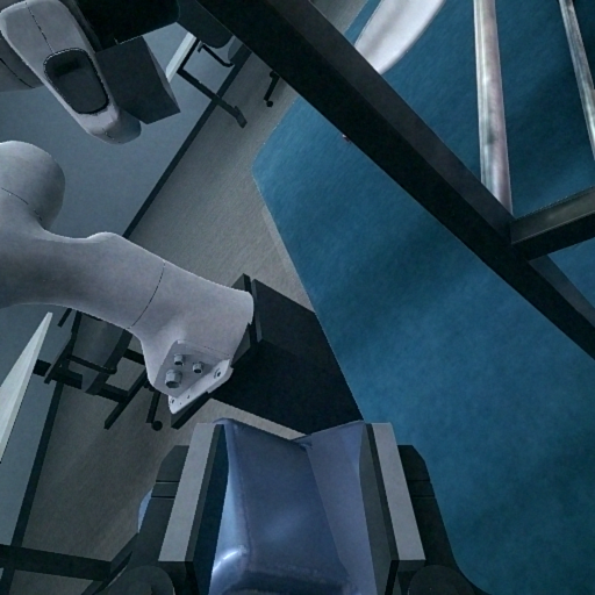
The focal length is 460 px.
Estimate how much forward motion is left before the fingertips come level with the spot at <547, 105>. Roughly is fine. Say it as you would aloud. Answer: Thirty-seven centimetres
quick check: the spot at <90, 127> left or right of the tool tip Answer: Left
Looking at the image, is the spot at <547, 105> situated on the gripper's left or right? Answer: Right
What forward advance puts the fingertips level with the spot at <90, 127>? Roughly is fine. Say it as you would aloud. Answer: Eighteen centimetres
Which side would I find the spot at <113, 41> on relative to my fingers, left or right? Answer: Left
